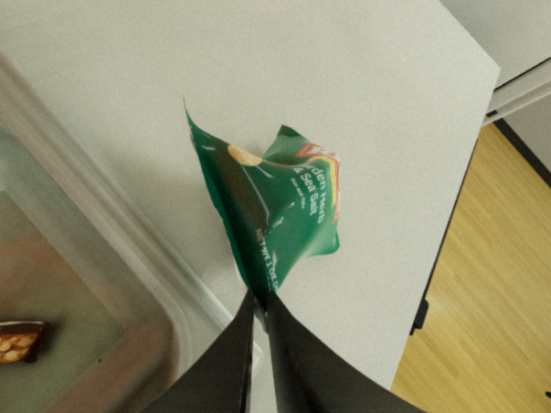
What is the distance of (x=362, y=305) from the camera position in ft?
0.719

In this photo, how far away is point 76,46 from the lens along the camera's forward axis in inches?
6.34

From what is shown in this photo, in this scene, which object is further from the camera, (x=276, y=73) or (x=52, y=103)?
(x=276, y=73)

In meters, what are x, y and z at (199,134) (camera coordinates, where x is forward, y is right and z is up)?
(0.112, -0.045, 0.041)

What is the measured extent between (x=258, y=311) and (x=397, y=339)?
0.189 metres

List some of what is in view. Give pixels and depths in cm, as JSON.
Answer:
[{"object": "green chip bag", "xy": [283, 216], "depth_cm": 10.4}]

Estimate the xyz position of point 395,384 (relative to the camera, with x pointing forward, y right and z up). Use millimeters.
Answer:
(1240, 624, -973)

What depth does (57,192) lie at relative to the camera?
191 millimetres

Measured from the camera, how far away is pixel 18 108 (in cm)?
12.7

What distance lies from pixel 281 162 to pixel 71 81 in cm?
19.0

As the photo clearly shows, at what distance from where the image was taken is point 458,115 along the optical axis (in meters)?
0.500

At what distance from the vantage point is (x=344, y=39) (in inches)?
15.33

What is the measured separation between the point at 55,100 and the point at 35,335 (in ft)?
0.670

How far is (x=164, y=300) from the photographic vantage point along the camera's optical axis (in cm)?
13.7

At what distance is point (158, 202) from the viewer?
15.6 cm

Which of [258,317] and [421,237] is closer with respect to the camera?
[258,317]

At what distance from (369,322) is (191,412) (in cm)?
22.5

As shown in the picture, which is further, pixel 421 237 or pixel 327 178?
pixel 421 237
